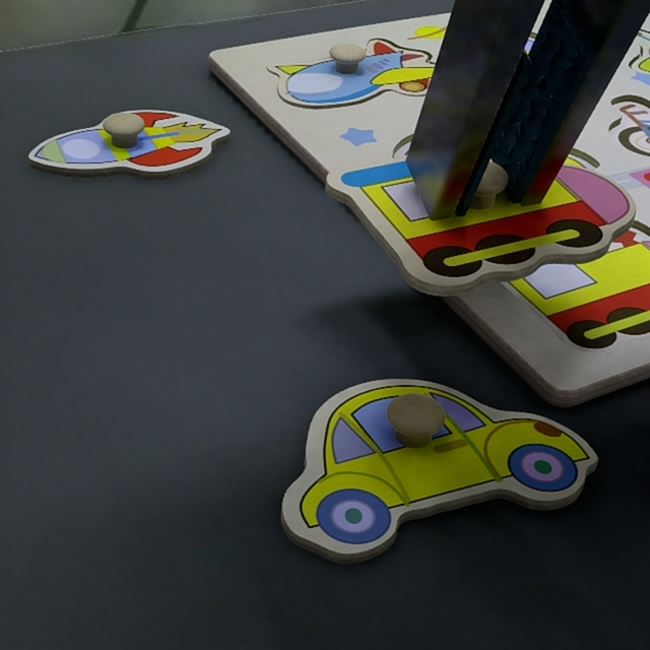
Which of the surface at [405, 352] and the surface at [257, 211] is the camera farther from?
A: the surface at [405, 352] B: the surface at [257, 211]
B: the surface at [257, 211]
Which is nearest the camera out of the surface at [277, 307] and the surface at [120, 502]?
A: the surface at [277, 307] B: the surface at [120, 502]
B: the surface at [120, 502]
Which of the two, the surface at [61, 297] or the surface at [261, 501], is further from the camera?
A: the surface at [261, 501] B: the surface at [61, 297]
B: the surface at [61, 297]
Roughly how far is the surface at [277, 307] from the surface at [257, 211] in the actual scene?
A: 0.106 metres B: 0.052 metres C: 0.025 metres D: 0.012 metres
B: 0.052 metres
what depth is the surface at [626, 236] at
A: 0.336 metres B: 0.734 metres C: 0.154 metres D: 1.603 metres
A: 0.336 metres
